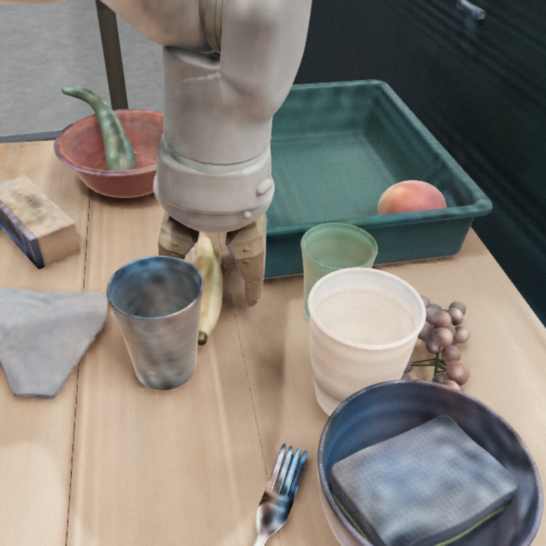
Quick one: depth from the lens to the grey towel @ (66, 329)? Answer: 56.8cm.
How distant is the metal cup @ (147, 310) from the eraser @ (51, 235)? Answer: 17.1cm.
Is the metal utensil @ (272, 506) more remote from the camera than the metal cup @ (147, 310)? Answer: No.
